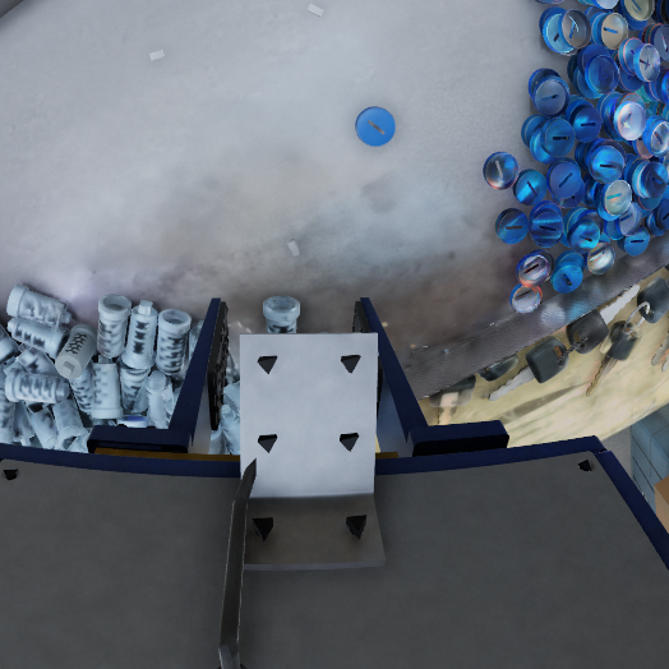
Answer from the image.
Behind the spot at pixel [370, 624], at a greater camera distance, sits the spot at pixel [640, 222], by 0.164 m.
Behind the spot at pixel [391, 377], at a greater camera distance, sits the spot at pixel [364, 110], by 0.049 m.
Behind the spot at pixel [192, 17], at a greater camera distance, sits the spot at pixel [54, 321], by 0.050 m.
